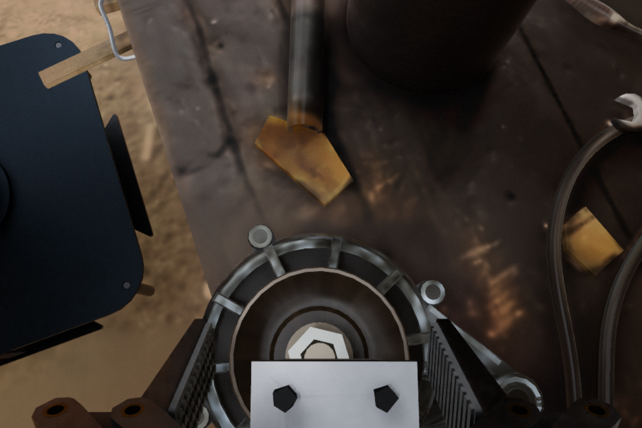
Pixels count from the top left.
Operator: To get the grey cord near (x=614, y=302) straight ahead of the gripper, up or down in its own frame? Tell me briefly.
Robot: The gripper should go down.
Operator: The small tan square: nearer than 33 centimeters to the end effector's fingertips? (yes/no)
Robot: Yes
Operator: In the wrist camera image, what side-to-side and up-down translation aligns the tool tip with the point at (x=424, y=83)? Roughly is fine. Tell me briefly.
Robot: About 7 centimeters right and 10 centimeters up.
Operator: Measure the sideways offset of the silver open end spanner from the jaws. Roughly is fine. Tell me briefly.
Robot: Just about 21 centimeters right.
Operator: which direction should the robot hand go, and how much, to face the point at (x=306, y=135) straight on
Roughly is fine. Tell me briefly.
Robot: That's 1 centimeter left and 6 centimeters up.
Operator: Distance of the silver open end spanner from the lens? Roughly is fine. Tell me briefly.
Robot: 33 centimeters.
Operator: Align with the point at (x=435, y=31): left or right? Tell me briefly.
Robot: The point at (x=435, y=31)? right.
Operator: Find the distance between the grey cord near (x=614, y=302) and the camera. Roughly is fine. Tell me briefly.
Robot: About 31 centimeters.
